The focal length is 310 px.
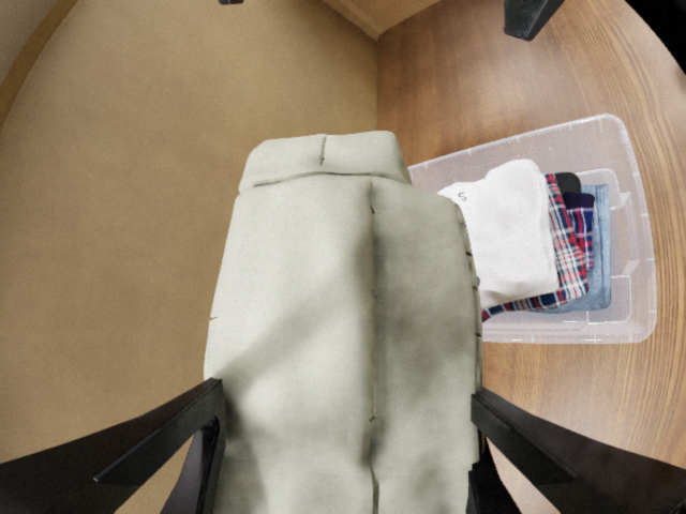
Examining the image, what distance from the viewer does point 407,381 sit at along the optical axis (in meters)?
0.081

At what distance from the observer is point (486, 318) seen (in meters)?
0.383

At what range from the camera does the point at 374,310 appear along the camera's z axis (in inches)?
3.42

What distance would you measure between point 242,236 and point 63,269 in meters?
0.380

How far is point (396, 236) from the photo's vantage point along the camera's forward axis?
9.6 centimetres

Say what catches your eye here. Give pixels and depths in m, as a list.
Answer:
- folded cream trousers (331,391): 0.076 m

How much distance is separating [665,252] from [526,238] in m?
0.257

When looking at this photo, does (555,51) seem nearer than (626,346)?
No

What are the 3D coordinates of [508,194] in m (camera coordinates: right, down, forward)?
(0.210, -0.080, 0.349)

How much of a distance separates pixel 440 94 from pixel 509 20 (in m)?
0.649

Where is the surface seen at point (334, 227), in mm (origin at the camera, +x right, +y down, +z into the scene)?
(-2, -9, 93)

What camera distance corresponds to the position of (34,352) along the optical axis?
0.809 feet

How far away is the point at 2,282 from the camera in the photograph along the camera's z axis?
0.222 m

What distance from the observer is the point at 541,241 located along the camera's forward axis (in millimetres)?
297

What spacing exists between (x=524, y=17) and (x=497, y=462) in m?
0.583

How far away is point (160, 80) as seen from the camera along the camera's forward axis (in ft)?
1.276

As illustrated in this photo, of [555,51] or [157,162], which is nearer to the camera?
[157,162]

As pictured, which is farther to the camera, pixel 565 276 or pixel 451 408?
pixel 565 276
